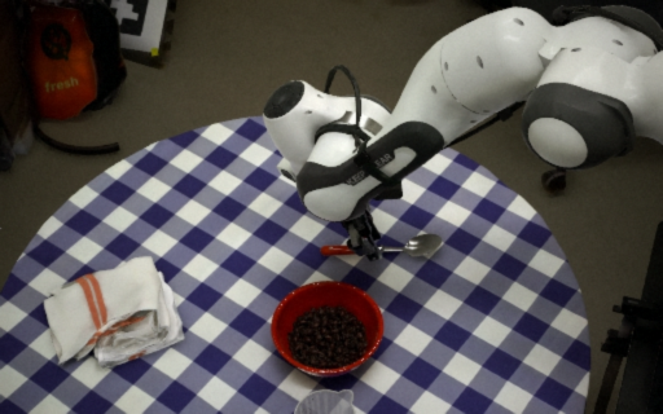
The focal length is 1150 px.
the white towel at (119, 330) distance to camera:
169 centimeters
far object the point at (198, 45) vs the red bowl at (282, 312):
the point at (198, 45)
the spoon at (434, 241) camera distance:
182 centimeters
estimated depth of the point at (295, 305):
172 centimeters
